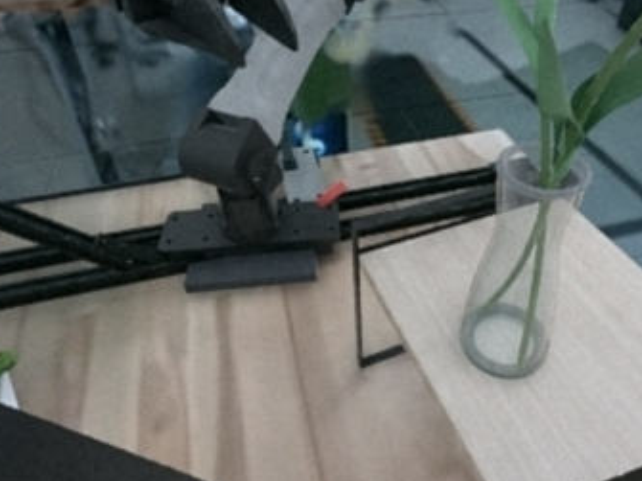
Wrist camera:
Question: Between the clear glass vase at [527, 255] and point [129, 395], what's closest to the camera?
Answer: The clear glass vase at [527, 255]

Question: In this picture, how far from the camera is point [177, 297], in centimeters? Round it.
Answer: Around 61 cm

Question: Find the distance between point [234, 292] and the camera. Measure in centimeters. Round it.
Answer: Around 61 cm

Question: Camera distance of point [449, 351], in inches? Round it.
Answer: Around 14 in

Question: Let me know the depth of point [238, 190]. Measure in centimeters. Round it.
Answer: Around 53 cm

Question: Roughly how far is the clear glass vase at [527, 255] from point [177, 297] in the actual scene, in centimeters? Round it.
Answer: Around 43 cm

